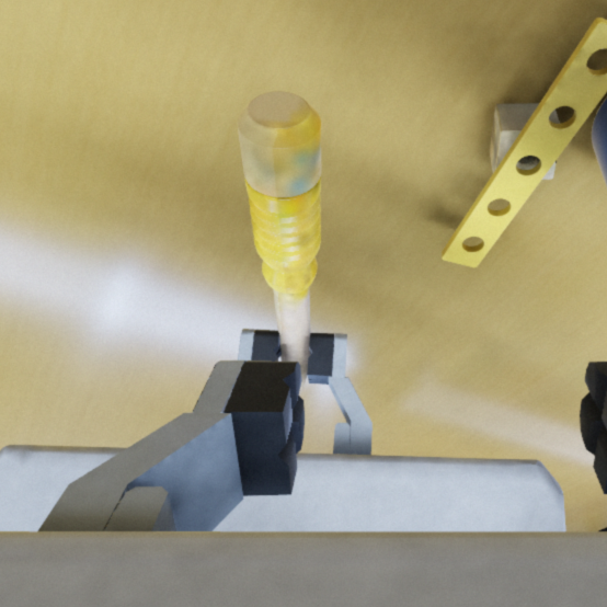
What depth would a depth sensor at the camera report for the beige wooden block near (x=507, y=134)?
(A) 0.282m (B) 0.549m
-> (A)
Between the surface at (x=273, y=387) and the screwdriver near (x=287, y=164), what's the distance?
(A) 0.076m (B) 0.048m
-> (A)
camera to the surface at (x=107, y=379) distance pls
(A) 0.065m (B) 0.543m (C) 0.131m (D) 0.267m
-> (B)
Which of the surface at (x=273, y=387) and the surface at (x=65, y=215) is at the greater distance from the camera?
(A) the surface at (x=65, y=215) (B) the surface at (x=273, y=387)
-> (A)
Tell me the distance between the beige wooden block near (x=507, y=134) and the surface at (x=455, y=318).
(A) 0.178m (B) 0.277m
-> (A)
